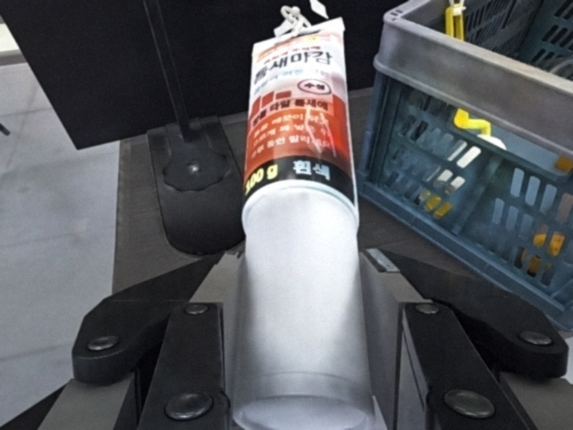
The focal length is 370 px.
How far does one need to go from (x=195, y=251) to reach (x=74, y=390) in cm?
26.2

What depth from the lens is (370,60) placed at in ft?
1.398

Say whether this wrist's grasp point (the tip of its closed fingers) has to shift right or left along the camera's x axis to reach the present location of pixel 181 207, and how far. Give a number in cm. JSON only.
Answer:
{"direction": "left", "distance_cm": 9.9}

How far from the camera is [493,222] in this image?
258 millimetres

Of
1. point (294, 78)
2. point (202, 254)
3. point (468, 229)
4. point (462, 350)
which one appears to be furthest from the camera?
point (202, 254)

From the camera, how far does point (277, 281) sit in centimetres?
8.1

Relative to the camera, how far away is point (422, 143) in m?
0.380

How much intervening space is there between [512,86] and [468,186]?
8.0 centimetres

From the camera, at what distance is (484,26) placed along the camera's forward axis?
330 mm

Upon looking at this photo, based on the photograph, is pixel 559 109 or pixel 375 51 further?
pixel 375 51

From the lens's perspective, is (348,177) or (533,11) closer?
(348,177)

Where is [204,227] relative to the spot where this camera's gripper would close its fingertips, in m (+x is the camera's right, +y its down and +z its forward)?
(-0.075, -0.013, 0.218)

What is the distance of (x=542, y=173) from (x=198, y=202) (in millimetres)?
260

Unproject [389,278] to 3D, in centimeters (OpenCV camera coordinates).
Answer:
(2.1, 1.3, 7.7)

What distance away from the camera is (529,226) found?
310mm

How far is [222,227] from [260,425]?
0.809ft

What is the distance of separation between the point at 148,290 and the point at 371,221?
274mm

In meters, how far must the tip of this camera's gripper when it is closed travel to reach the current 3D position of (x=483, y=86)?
0.172

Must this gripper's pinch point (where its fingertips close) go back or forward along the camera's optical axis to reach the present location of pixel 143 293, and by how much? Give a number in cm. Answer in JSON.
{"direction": "back", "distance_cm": 3.3}

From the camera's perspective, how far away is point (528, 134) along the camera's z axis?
197 mm

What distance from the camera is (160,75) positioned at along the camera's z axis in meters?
0.369

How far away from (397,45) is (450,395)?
0.760 ft

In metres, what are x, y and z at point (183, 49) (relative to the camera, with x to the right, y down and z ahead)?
(-0.099, -0.160, 0.358)

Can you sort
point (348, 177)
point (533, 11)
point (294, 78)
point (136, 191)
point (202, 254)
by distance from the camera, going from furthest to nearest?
point (533, 11)
point (136, 191)
point (202, 254)
point (294, 78)
point (348, 177)

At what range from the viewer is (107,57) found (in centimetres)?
34.1

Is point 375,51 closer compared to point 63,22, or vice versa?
point 63,22

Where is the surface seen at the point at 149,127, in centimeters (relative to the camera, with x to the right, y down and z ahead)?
(-15.0, -9.6, 40.6)
